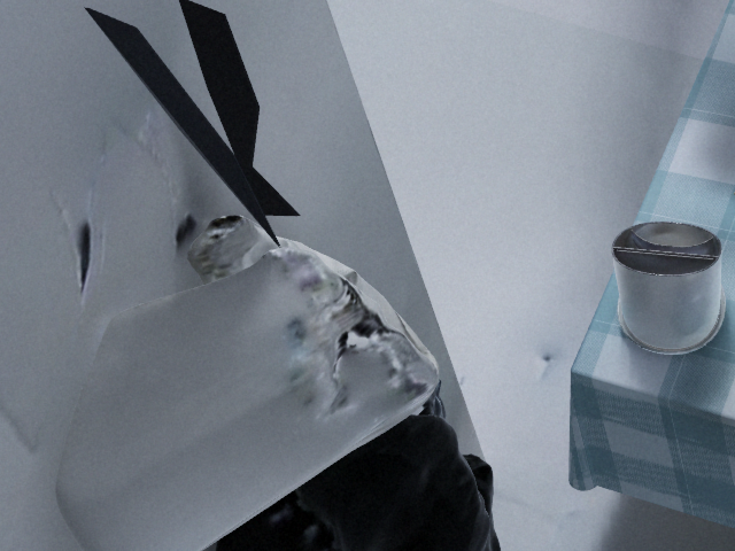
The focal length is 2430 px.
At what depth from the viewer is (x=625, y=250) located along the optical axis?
257.7 cm

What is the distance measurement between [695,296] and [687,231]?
0.109 meters

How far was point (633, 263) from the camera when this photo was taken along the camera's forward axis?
2602 millimetres

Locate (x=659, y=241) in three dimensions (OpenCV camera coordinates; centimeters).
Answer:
(32.2, -3.7, 267.6)

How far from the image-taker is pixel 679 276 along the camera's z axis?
2517 mm

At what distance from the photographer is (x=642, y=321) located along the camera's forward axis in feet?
8.618

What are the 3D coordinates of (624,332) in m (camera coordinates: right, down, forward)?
(0.284, 0.063, 2.683)

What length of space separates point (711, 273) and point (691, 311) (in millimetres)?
60

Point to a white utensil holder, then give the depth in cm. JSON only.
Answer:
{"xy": [657, 263], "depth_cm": 259.2}

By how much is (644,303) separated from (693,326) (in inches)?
2.91

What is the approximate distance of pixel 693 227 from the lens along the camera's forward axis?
2.638 meters

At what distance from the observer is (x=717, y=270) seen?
2.567 meters

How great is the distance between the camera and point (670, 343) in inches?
104.48

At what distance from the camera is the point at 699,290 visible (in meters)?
2.561
